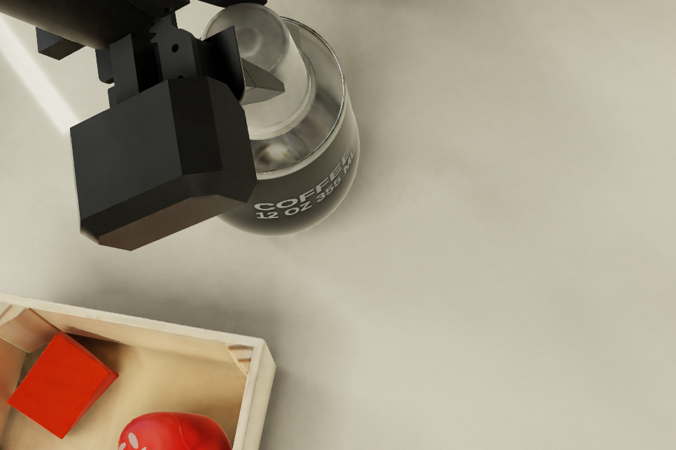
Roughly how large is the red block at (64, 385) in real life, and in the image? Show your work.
Physical size ≈ 4.1 cm
Edges: (37, 423), (89, 352)
Size in pixels = √((89 − 37)² + (423 − 352)²) = 88 px
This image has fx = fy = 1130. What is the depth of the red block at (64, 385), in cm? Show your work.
Depth = focal length × physical size / size in pixels = 1130 × 4.1 / 88 = 52.6 cm
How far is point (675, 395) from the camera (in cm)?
55.6
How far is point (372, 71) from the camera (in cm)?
63.5
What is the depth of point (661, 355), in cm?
56.4
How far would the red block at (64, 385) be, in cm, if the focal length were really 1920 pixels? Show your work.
Depth = focal length × physical size / size in pixels = 1920 × 4.1 / 88 = 89.5 cm
